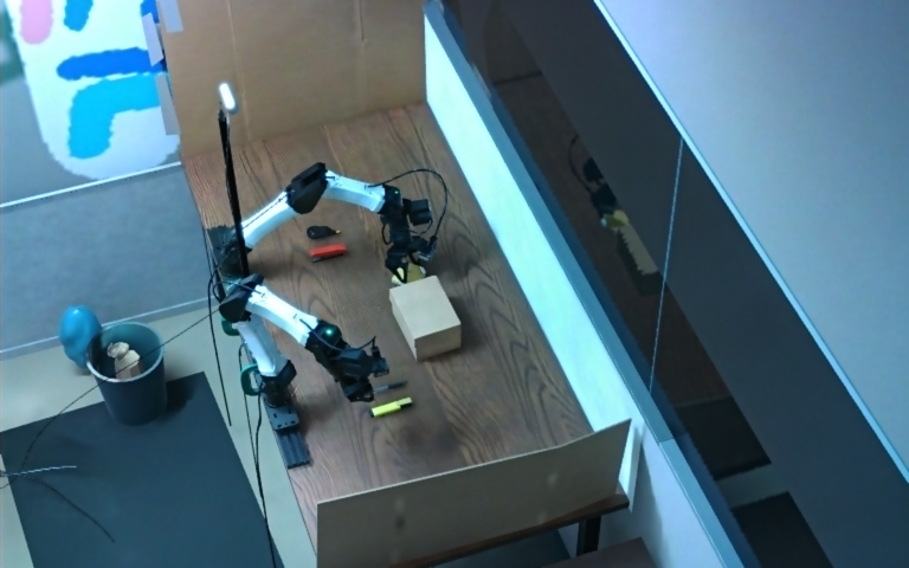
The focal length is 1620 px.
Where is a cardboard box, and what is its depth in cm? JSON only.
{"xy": [436, 326], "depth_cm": 444.1}
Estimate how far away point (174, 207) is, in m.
5.224
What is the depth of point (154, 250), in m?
5.330
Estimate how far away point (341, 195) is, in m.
4.464
